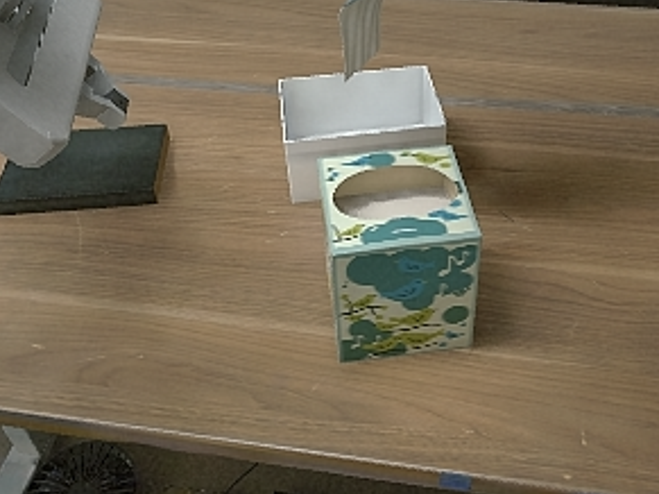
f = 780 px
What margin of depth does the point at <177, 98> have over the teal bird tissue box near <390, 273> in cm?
About 36.6 centimeters.
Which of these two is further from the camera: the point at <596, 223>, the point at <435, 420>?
The point at <596, 223>.
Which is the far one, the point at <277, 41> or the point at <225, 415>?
The point at <277, 41>.
